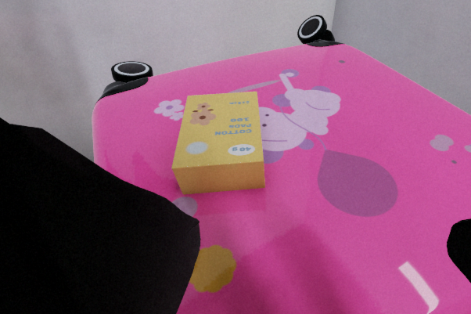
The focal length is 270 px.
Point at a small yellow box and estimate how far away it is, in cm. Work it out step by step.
Position in the image: (221, 120)
Edge pixels: (176, 146), (262, 138)
Span in pixels = sqrt((262 - 176)^2 + (146 - 138)^2) = 86 px
True span ≈ 6.5 cm
Distance = focal length * true span / span in pixels = 270 * 6.5 / 86 = 20.4 cm
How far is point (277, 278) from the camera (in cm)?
16.8
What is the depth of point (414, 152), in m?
0.247
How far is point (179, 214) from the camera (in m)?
0.076
